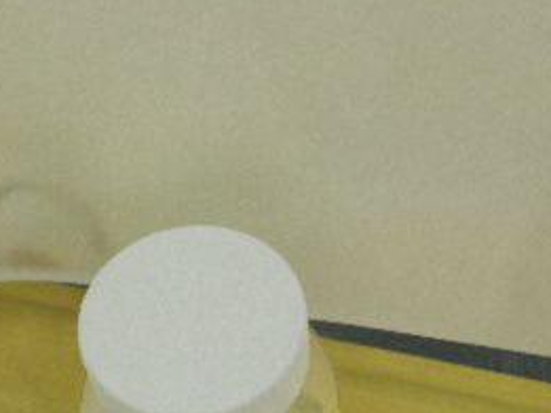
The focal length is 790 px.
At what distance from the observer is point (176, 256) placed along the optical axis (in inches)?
6.72

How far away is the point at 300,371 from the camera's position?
162 millimetres

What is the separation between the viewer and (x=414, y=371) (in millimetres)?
285

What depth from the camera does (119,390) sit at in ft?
0.49

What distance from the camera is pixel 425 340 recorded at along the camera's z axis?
3.749 ft

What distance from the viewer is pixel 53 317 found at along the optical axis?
1.001 ft

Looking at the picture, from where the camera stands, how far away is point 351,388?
282 millimetres

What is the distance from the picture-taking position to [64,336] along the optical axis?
0.981 feet

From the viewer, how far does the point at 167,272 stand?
0.17m
